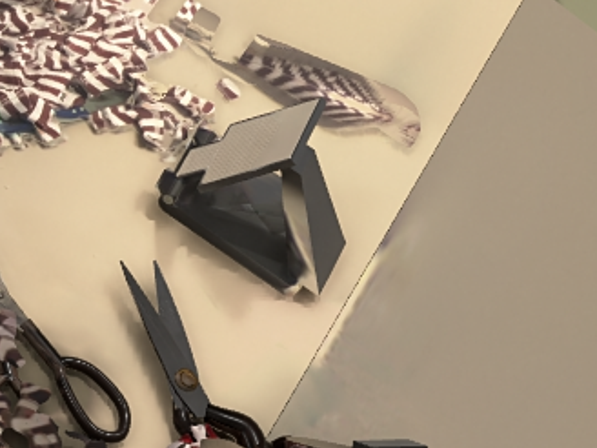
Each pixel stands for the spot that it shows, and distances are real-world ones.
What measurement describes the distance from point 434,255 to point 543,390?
0.393 ft

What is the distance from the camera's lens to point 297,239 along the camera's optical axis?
8.444 feet

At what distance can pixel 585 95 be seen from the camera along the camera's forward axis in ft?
9.311

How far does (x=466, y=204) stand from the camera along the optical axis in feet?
8.937

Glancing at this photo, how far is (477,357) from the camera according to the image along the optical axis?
2.655m

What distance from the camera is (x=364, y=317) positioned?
2624 mm

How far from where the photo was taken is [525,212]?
2.748 m

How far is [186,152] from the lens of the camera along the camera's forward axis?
2.609m

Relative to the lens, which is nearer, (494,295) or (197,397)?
(197,397)

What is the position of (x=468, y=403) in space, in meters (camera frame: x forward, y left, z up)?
(2.630, -0.115, -0.122)

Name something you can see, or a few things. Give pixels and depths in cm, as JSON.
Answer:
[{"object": "large black scissors", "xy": [173, 345], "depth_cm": 250.7}, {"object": "black folding stand", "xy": [244, 186], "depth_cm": 261.5}, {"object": "striped fabric", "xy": [352, 97], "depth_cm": 271.5}]

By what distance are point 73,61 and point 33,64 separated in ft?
0.092

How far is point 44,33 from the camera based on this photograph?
2.589m

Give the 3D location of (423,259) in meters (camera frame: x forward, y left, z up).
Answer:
(2.677, -0.086, -0.025)

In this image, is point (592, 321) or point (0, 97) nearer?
point (0, 97)

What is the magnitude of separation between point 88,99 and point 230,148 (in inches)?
4.11

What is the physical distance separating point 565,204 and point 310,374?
0.953 ft
